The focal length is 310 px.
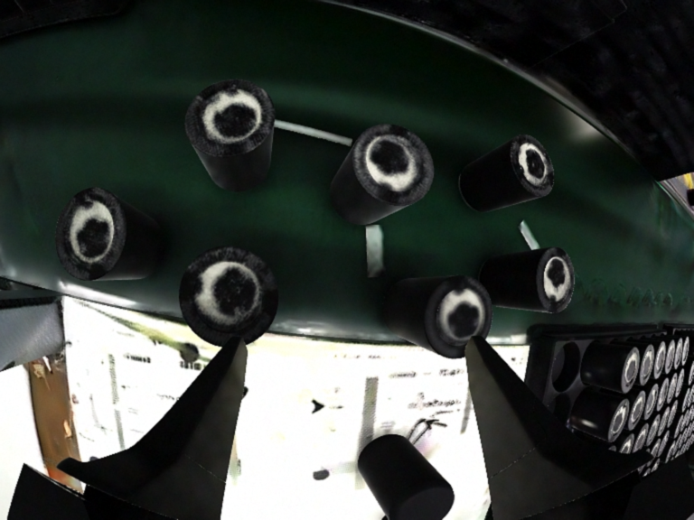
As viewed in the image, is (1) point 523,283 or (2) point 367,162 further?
(1) point 523,283

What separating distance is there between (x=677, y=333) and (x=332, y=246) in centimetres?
84.1

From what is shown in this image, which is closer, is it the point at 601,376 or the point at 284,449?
the point at 284,449

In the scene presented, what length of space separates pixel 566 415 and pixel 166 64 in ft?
2.156

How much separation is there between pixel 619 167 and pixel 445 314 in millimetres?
585

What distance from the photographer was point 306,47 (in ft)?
0.966

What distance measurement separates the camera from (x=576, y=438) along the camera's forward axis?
62 mm

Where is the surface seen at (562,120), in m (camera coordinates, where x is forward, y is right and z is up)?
(0.397, 0.360, 0.233)

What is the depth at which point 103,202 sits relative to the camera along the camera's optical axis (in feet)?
0.508

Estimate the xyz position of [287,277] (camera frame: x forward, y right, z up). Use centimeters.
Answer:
(27.6, -5.3, -1.6)

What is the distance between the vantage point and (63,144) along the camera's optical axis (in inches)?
8.69

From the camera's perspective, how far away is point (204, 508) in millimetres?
70

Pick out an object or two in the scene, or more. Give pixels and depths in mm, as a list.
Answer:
- long white strip (332, 136): 292 mm

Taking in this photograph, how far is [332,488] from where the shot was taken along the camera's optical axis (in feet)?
0.850

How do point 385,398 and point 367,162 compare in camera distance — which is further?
point 385,398

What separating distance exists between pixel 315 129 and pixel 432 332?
0.712 feet

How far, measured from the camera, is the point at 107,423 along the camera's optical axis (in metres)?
0.209

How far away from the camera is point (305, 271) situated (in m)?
0.280
